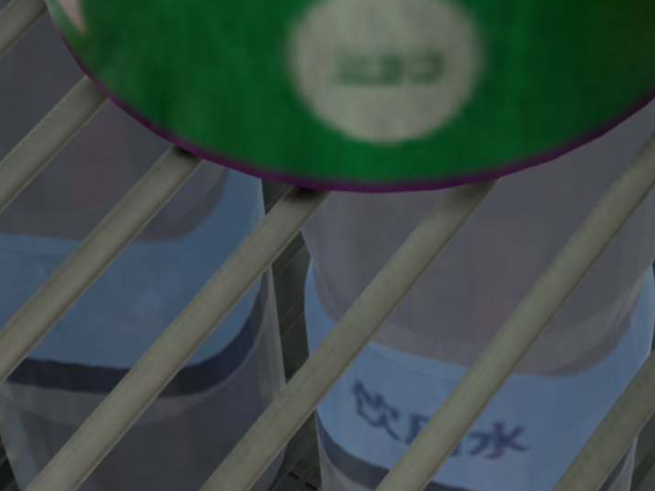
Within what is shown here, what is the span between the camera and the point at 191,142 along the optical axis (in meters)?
0.152

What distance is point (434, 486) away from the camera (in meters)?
0.332

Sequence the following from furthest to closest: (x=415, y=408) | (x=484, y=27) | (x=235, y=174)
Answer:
(x=235, y=174) → (x=415, y=408) → (x=484, y=27)

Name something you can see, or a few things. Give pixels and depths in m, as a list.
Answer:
- wire shelf (634, 486): 0.416 m

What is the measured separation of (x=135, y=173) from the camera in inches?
12.15

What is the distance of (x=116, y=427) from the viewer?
0.148 m

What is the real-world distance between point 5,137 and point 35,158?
0.451ft

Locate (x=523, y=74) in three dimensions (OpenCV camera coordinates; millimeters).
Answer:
(13, -12, 141)

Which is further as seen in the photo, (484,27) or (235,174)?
(235,174)

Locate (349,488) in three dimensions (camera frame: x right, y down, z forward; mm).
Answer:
(4, 41, 353)

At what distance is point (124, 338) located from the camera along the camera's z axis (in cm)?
34.1

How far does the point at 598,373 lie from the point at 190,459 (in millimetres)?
92

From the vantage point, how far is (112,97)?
0.155 metres

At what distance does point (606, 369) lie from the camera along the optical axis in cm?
31.7

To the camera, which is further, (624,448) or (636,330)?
(636,330)

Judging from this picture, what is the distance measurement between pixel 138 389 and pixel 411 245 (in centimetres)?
2.3

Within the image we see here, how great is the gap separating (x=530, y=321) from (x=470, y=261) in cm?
12.8

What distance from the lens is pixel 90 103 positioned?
164 millimetres
